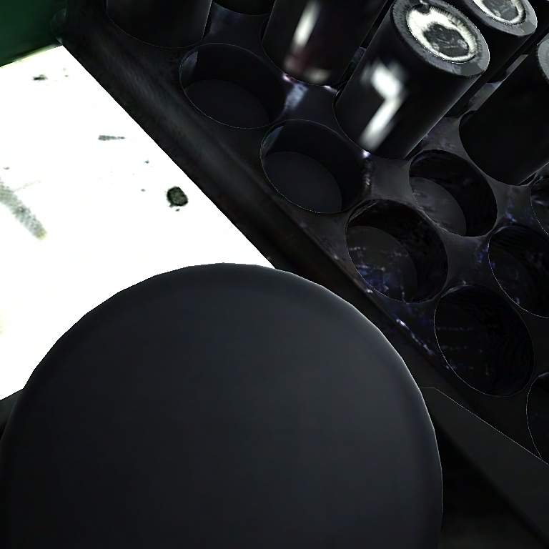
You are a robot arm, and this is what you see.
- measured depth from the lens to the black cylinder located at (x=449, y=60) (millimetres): 250
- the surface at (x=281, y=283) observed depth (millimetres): 63
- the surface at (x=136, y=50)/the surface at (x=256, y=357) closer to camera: surface at (x=256, y=357)
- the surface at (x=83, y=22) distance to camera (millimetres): 280
